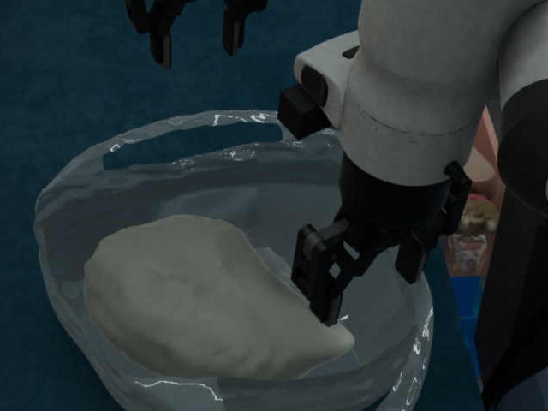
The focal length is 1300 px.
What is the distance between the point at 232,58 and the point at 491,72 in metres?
0.803

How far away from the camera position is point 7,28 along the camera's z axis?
1.585 meters

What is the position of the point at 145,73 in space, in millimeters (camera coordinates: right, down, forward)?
(-151, -156, 1529)

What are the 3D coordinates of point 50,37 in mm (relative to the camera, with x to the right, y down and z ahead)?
(-271, -204, 1575)

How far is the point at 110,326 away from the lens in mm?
1145

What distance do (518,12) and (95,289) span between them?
0.541m

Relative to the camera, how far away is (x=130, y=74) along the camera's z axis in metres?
1.525

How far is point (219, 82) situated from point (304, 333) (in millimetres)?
478

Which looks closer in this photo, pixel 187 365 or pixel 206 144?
pixel 187 365

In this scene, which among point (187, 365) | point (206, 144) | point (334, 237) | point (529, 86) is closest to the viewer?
point (529, 86)

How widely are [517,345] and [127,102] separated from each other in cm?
51.4

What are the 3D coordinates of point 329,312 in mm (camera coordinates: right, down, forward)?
(40, 77, 940)

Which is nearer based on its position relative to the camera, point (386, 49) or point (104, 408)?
point (386, 49)

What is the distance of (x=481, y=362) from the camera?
163.6 cm

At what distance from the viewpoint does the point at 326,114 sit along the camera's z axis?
85.4 centimetres

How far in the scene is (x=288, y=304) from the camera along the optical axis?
1138mm

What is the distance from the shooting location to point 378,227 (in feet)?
2.919

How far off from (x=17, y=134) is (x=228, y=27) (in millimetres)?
370

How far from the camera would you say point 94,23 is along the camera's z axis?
1.600 meters

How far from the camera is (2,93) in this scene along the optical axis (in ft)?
4.885

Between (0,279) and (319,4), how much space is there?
598mm

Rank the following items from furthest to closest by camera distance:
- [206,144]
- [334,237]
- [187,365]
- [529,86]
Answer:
[206,144] > [187,365] > [334,237] > [529,86]

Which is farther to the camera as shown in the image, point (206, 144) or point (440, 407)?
point (206, 144)
